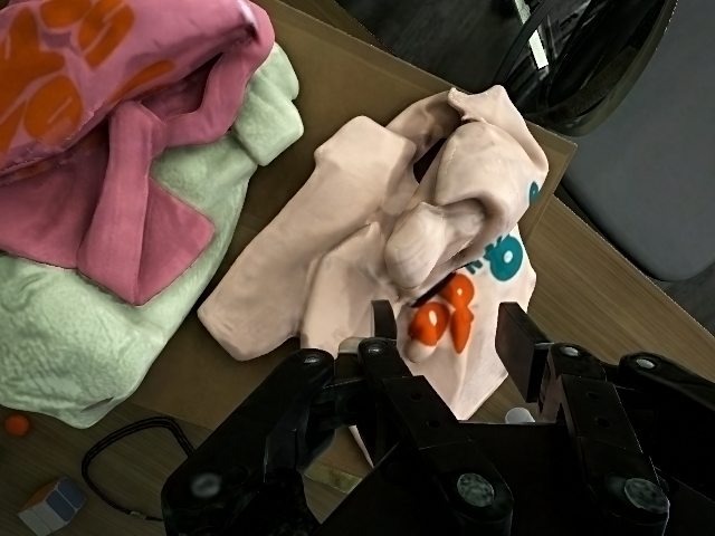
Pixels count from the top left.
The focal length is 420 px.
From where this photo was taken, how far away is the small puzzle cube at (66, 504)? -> 67.8 centimetres.
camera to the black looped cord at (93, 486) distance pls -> 69.8 centimetres.
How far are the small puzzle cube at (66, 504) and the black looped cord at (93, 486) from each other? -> 4.1 centimetres.
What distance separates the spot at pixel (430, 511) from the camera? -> 7.4 centimetres.
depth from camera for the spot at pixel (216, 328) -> 31.6 centimetres.
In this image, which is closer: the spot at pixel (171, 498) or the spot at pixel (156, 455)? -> The spot at pixel (171, 498).
